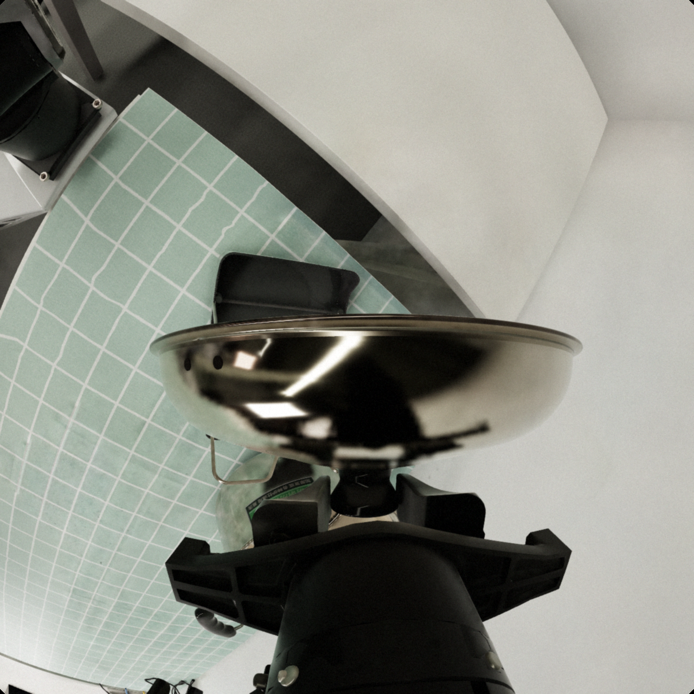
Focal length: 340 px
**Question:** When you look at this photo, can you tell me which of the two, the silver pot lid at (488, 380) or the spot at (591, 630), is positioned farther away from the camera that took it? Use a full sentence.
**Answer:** Comparing the spot at (591, 630) and the silver pot lid at (488, 380), the more distant object is the spot at (591, 630).

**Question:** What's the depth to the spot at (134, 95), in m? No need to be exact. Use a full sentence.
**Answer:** Relative to the camera, the spot at (134, 95) sits at a depth of 0.67 metres.

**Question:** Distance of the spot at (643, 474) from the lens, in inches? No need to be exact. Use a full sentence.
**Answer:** The range from the camera to the spot at (643, 474) is 11 inches.

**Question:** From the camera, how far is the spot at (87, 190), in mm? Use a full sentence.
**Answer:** The camera is separated from the spot at (87, 190) by 220 millimetres.

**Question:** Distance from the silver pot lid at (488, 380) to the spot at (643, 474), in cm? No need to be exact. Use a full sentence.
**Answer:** The direct distance between the spot at (643, 474) and the silver pot lid at (488, 380) works out to 40 centimetres.

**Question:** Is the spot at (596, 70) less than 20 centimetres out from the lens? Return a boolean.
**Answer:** False

